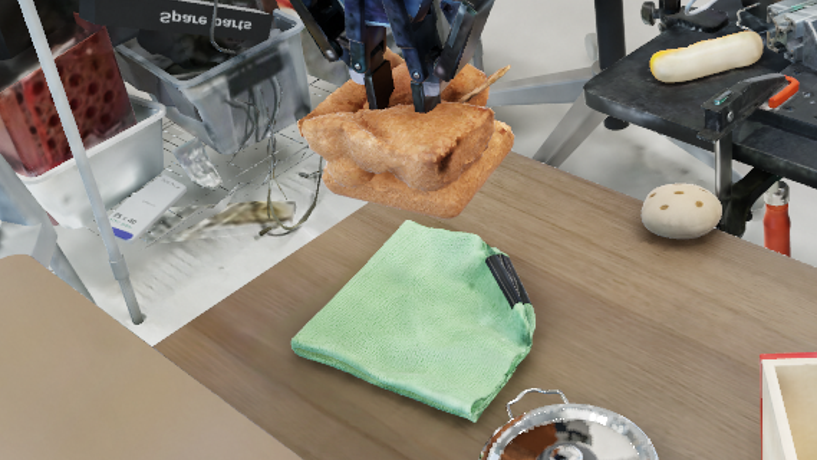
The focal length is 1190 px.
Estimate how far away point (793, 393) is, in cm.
61.8
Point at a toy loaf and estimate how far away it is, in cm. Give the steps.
Position in the image: (666, 65)
Edges: (652, 71), (762, 45)
Size in the image = sqrt((762 - 652)**2 + (71 - 45)**2) = 113 px
Physical size ~ 9.6 cm
Depth = focal length * physical size / size in the image = 1190 * 9.6 / 113 = 101.1 cm
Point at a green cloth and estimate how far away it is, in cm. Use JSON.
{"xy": [437, 322], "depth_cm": 81.4}
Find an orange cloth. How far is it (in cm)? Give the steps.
Position in the image: (405, 141)
Edges: (304, 117), (512, 147)
Size in the image = sqrt((512 - 304)**2 + (147 - 117)**2) = 210 px
Physical size ~ 13.6 cm
Depth = focal length * physical size / size in the image = 1190 * 13.6 / 210 = 77.1 cm
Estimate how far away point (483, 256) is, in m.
0.83
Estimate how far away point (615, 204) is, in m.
0.90
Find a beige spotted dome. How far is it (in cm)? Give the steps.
Position in the image: (672, 203)
Edges: (642, 211), (722, 211)
Size in the image = 722 - 642 = 80 px
Physical size ~ 5.5 cm
Depth = focal length * physical size / size in the image = 1190 * 5.5 / 80 = 81.8 cm
